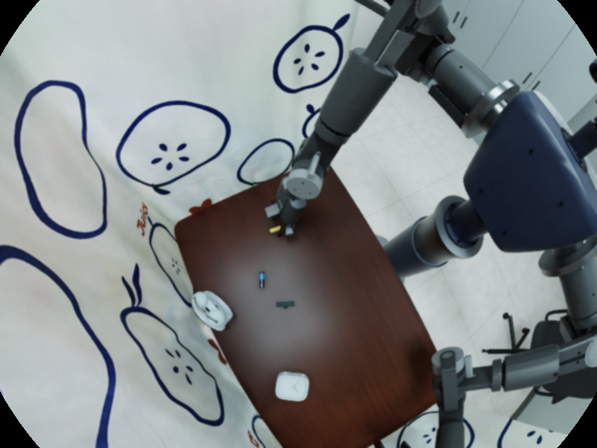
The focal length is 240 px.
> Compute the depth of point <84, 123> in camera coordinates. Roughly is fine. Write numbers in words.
twenty-nine centimetres
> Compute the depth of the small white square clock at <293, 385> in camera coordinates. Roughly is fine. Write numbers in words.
fifty-six centimetres
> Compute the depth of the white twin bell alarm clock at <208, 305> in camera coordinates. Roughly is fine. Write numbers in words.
fifty-five centimetres
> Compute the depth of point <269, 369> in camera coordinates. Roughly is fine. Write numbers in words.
sixty centimetres
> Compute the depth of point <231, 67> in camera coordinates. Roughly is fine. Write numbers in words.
thirty-five centimetres
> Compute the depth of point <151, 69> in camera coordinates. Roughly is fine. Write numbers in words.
twenty-eight centimetres
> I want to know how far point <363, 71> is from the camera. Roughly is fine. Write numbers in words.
twenty centimetres
